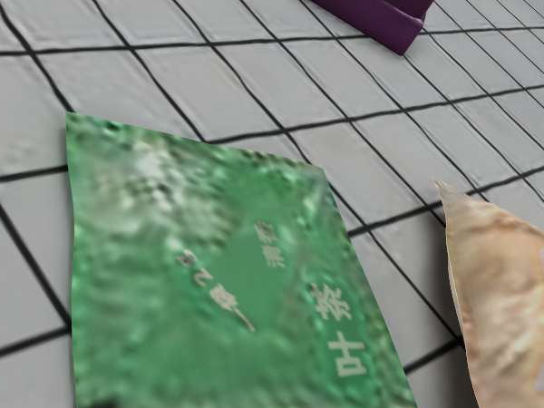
- How much distance separates the camera from the green packet at column 166, row 225?
A) 79 cm B) 41 cm C) 22 cm
- C)
- Please tell me the depth of the spot at column 302, row 342 as seen from the camera.
A) 11 cm B) 6 cm C) 3 cm D) 21 cm
- D)
- Give me the depth of the spot at column 247, row 199.
A) 42 cm B) 24 cm
- B)
- Find the depth of the spot at column 98, row 309.
A) 36 cm B) 65 cm C) 20 cm
- C)
- what depth is the spot at column 347, row 233 at
A) 26 cm B) 6 cm C) 13 cm D) 52 cm
- A)
- Distance of the spot at column 379, row 368 from the lens?
A) 12 cm B) 22 cm C) 4 cm D) 6 cm
- B)
